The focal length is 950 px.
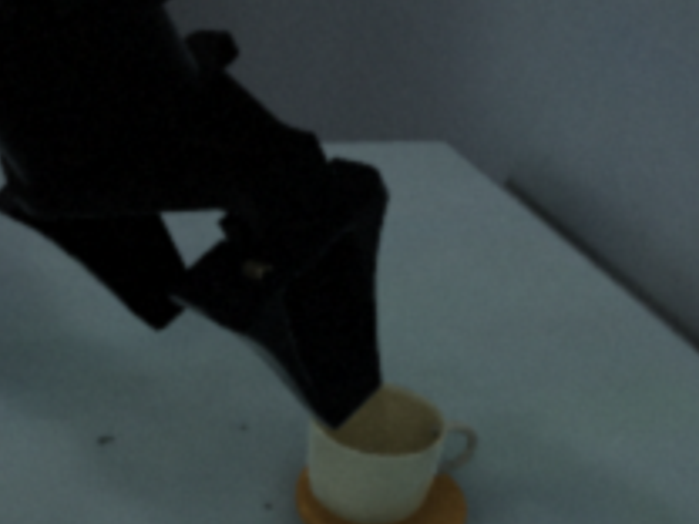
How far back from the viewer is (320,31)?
1.240 meters

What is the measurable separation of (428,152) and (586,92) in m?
0.187

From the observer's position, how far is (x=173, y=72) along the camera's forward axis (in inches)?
9.63

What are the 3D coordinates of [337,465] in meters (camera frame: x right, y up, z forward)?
(-0.005, -0.080, 0.363)

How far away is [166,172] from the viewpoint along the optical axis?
0.224 m

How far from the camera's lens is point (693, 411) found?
50.8 cm

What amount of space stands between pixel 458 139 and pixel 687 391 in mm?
401

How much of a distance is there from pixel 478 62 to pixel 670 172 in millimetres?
273

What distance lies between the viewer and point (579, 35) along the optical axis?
2.293ft

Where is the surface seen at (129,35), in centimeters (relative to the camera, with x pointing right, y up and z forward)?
(-5.3, 5.3, 23.2)

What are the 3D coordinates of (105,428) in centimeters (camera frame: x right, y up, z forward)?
(-11.5, -7.8, 43.0)

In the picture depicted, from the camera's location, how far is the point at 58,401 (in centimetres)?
44.5

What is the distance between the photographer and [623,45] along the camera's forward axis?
0.652 meters

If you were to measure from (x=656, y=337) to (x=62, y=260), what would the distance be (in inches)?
14.30

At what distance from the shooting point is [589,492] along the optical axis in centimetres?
43.2

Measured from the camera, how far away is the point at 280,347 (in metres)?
0.230
